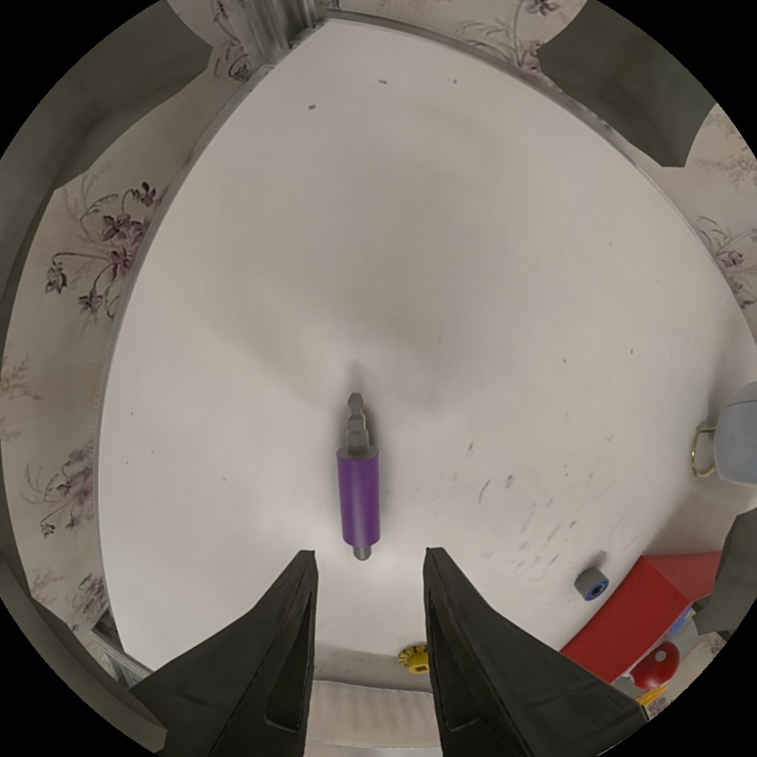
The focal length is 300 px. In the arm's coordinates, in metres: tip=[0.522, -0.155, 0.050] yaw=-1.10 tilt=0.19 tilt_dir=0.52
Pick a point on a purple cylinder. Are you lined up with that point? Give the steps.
Purple cylinder: pixel (358, 469)
Where the gripper would land: (372, 512)
Gap right in the picture ≈ -0.005 m
Gap up in the picture ≈ 0.022 m
Picture right, in the arm's axes = (cos(yaw), sin(yaw)) = (cos(-1.10), sin(-1.10)) = (0.454, -0.891)
Picture up, in the arm's axes = (-sin(yaw), cos(yaw)) = (0.891, 0.454)
Move = gap right × picture right + gap up × picture up = -0.005 × (0.454, -0.891) + 0.022 × (0.891, 0.454) = (0.017, 0.014) m
Target = tip + move = (0.522, -0.155) + (0.017, 0.014) = (0.539, -0.141) m
Length of the move = √(0.017² + 0.014²) = 0.022 m
Lined up (within 0.02 m)? 0.022 ≥ 0.02, so no
